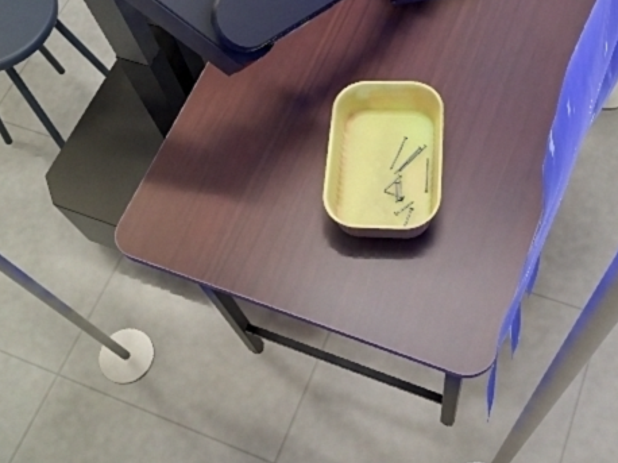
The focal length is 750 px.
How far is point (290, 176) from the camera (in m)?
1.173
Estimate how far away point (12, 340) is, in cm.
190.9
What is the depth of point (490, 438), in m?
1.697
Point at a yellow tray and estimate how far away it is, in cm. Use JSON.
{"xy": [369, 150], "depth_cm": 117.4}
